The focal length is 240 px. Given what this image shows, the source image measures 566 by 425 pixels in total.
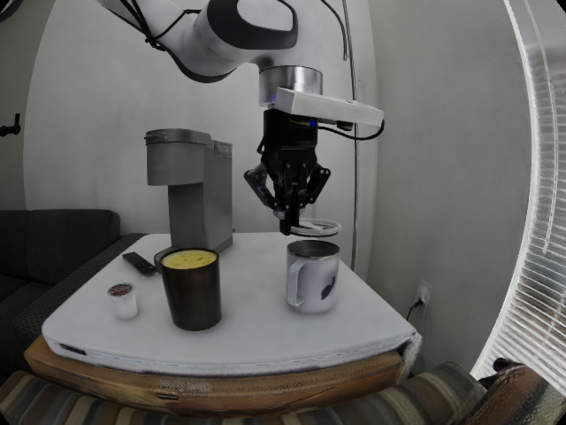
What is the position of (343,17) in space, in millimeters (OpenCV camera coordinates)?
(309, -995, 903)

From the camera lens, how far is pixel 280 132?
0.281 metres

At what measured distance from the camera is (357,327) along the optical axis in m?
0.318

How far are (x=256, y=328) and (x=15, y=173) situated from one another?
1.672m

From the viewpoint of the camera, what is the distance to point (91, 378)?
0.636ft

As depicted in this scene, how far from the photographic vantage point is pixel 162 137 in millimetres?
399

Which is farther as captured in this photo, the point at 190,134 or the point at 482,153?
the point at 482,153

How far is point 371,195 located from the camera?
109.5 cm

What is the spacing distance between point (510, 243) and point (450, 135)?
1.259 ft

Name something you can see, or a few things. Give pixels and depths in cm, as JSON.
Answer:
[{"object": "black remote control", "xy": [149, 270], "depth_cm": 44.8}, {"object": "gray coffee machine", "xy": [180, 167], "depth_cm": 43.3}, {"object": "candle jar", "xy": [183, 286], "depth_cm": 27.9}, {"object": "coffee pod", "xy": [124, 290], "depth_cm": 30.1}, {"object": "white mug", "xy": [307, 259], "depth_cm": 34.1}]

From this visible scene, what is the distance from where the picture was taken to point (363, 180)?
107.4cm

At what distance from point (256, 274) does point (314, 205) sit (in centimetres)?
61.3

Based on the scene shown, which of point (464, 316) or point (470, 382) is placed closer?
point (470, 382)

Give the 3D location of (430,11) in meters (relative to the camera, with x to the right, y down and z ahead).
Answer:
(0.539, -0.733, 0.530)

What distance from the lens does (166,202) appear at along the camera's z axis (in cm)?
96.0

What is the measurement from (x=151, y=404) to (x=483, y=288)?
2.577 feet

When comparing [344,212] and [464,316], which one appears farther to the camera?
[344,212]

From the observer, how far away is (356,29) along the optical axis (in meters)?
0.925
